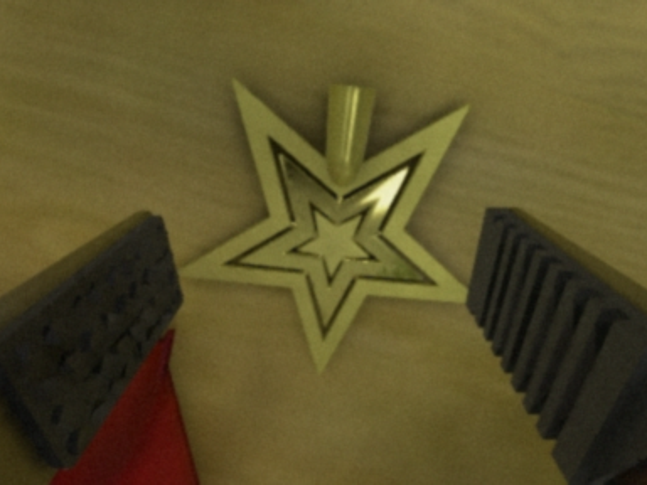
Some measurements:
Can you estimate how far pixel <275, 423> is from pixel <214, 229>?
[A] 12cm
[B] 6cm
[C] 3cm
[A] 12cm
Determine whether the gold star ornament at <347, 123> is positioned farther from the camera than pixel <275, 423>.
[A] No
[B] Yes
[A] No
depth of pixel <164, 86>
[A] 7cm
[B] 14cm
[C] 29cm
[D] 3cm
[B] 14cm
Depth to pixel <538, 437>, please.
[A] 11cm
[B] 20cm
[B] 20cm
